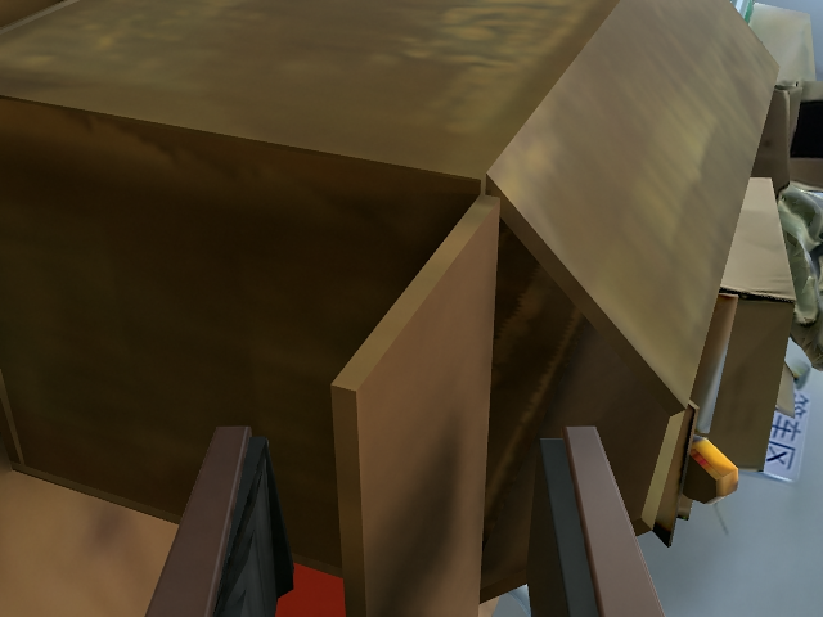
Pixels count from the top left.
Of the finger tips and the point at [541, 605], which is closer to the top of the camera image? The finger tips
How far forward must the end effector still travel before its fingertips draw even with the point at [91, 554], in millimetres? About 67 millimetres
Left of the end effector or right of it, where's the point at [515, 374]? Right
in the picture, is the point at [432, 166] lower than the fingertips No
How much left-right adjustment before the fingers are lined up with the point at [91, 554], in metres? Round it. 0.07 metres left
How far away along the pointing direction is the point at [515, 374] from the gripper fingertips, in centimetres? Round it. About 8 centimetres
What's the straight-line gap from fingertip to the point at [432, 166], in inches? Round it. About 2 inches
